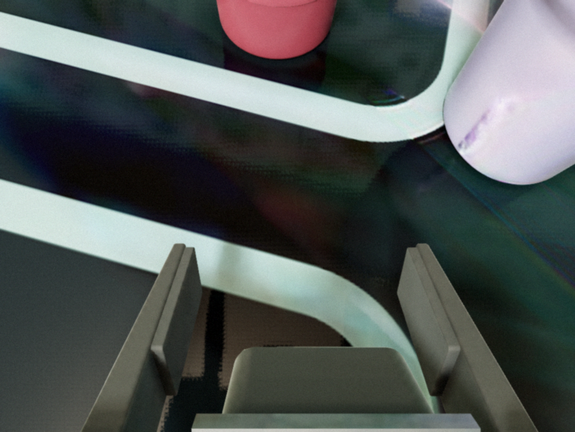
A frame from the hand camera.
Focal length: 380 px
**Question:** you're the gripper. is pixel (111, 164) less than 0.05 metres from your fingertips? Reply YES or NO.
**Answer:** NO.

**Question:** find the forward offset of pixel (241, 338) from the fingertips along the approach axis
I need it in meters.
**Answer:** 0.006

**Question:** How far are the gripper fingertips from pixel (283, 193) (meters)?
**Answer:** 0.062

**Question:** Relative to the gripper, how far over to the left or right is pixel (241, 338) (meters)? Positive means left.
**Answer:** 0.025

